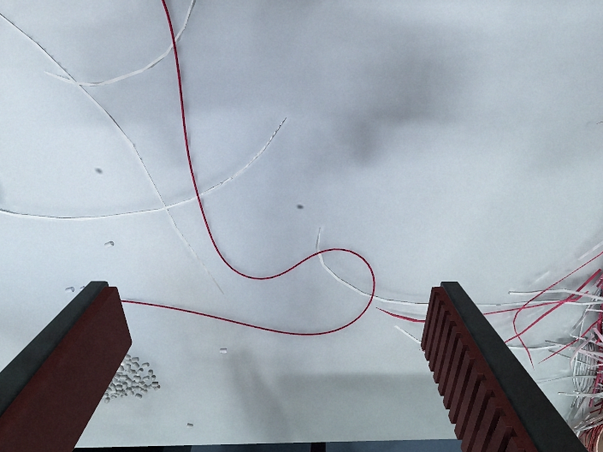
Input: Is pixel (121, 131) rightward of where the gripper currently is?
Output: no
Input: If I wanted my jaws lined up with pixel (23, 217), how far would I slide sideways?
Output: left by 13.3 cm
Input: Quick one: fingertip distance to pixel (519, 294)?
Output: ~16.5 cm
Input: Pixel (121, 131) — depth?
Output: ~17.3 cm
